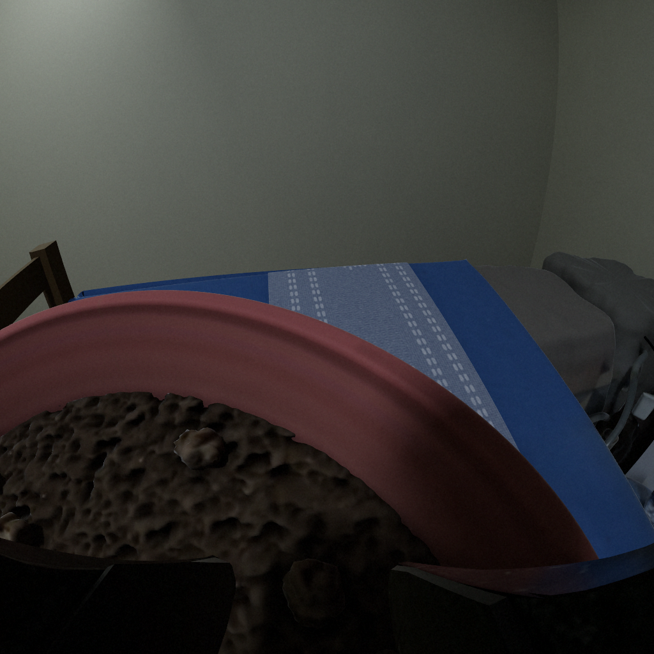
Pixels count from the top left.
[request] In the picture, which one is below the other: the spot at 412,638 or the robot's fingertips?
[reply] the spot at 412,638
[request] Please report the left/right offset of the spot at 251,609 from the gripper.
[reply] left: 0.020 m
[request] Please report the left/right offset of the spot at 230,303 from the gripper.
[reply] left: 0.034 m
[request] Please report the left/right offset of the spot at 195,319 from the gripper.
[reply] left: 0.051 m
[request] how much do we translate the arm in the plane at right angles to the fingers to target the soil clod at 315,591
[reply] right: 0.002 m; down: 0.023 m
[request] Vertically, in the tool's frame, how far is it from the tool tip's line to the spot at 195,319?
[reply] up: 0.053 m
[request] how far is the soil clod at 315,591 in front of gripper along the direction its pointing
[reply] 0.008 m
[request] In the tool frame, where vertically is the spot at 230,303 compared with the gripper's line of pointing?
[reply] up: 0.060 m
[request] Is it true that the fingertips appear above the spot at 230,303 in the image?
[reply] no
